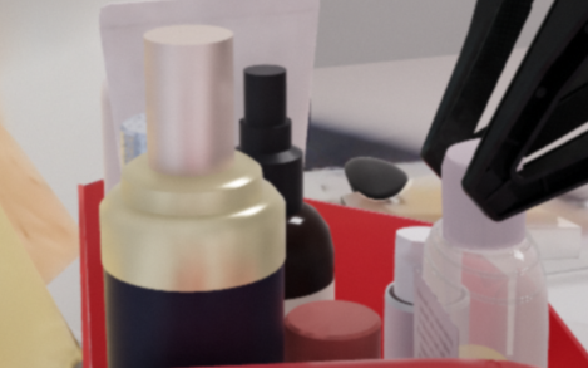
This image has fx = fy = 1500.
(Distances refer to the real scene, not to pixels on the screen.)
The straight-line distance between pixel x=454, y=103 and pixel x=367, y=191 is 123.7 centimetres.
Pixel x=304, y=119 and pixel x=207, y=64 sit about 14.8 centimetres from each other.
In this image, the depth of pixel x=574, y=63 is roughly 35.7 centimetres.
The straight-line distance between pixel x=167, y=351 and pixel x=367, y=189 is 125.8 centimetres.
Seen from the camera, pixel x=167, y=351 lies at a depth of 36.7 centimetres.
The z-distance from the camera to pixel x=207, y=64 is 35.7 centimetres.
